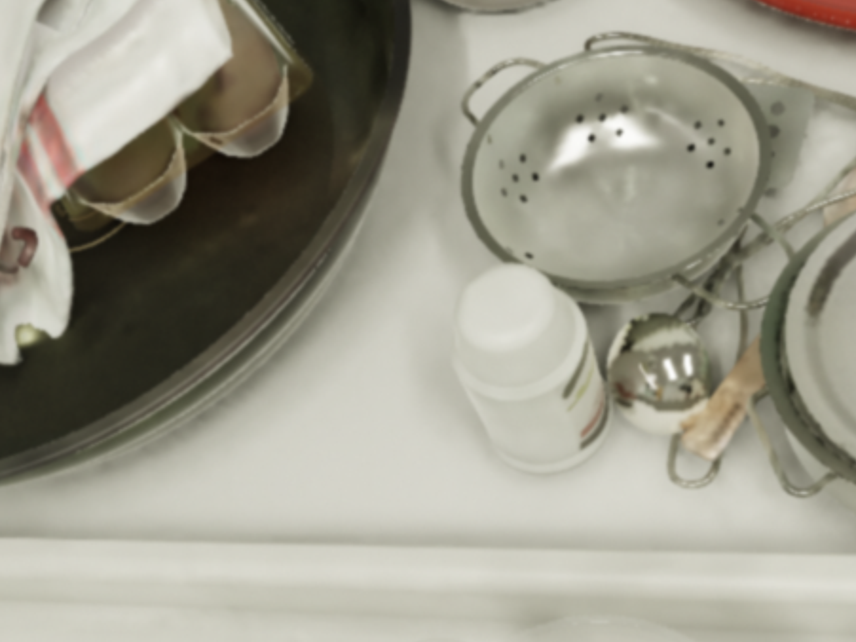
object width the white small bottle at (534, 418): 4 centimeters
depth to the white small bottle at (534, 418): 35 centimeters
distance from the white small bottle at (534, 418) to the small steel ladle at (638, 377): 4 centimeters
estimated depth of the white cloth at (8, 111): 41 centimeters
